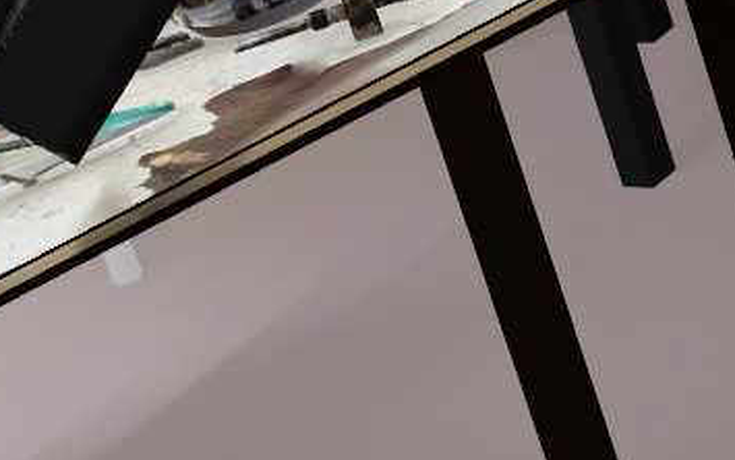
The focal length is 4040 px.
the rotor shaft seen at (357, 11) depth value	2.8 m
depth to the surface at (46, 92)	2.4 m
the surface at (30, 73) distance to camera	2.4 m
